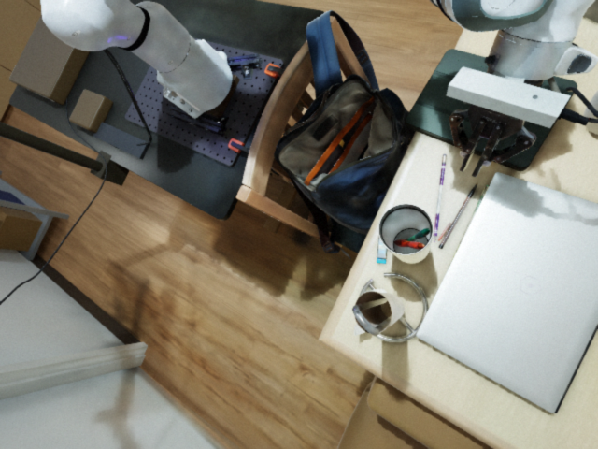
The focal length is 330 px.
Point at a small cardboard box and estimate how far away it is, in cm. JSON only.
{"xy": [95, 108], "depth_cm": 103.4}
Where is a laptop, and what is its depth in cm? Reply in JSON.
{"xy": [531, 267], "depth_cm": 56.4}
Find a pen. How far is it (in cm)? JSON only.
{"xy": [460, 211], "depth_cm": 63.4}
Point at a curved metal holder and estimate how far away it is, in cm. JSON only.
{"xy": [357, 307], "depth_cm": 38.3}
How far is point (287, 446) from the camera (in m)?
1.417
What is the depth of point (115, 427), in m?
1.316
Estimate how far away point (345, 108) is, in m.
0.736
